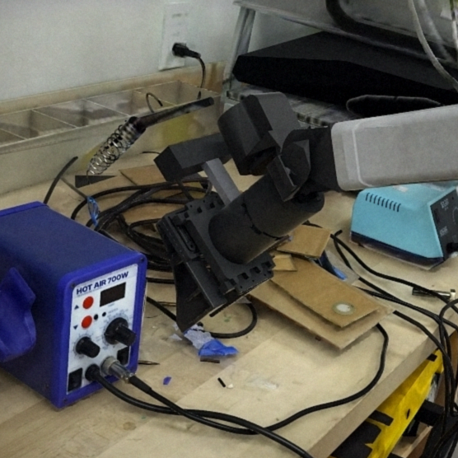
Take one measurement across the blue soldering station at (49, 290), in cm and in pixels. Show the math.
Physical size: about 20.1 cm
Opposite edges: (47, 205), (53, 405)
Size in pixels = sqrt((53 - 47)^2 + (405 - 205)^2) = 200 px
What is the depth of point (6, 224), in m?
0.83
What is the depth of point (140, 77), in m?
1.63
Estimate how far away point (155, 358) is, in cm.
91.5
